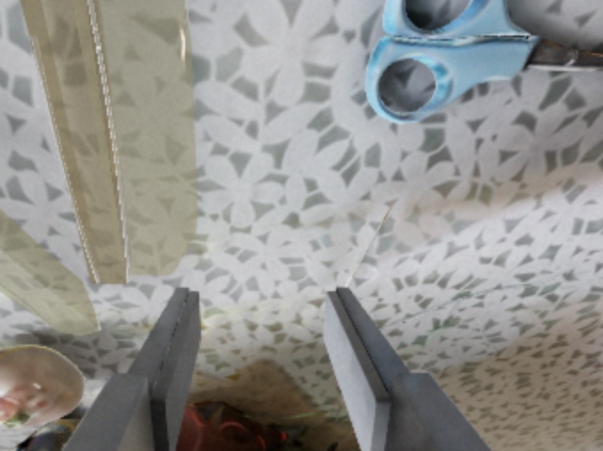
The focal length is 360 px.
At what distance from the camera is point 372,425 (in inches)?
2.89

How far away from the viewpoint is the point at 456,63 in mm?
122

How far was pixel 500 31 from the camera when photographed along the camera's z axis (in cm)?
11.9

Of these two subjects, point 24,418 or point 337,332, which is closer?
point 337,332

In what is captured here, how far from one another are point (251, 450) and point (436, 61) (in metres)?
0.233

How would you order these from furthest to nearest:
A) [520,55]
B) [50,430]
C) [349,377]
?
[50,430], [520,55], [349,377]

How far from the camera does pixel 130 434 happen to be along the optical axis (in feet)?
0.178

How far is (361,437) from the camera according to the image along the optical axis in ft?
0.261

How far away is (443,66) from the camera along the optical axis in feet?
0.399

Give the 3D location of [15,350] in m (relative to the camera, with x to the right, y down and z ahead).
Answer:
(-0.142, 0.062, 0.158)

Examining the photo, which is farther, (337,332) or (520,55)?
(520,55)

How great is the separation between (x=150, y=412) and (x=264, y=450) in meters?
0.201

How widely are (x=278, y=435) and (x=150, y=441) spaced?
0.696 feet

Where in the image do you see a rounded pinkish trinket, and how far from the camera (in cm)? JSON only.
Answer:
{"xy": [31, 380], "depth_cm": 15.5}

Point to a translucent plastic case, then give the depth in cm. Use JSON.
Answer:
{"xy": [91, 18], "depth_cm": 8.8}

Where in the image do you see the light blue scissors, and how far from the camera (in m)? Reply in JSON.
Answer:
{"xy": [498, 54], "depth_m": 0.123}

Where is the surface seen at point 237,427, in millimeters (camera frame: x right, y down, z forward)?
(-43, 132, 228)

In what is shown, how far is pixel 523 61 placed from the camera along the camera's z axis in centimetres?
12.6

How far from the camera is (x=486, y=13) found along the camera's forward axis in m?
0.115

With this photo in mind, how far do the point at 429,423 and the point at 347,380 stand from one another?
0.112 feet
